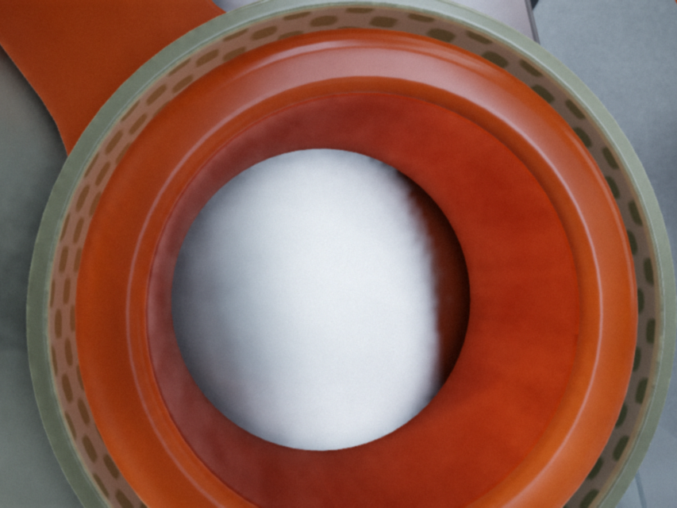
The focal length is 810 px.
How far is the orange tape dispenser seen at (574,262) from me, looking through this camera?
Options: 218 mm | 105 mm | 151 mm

105 mm

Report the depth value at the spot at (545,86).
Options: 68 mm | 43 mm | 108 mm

108 mm

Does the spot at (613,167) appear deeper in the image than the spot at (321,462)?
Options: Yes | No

No

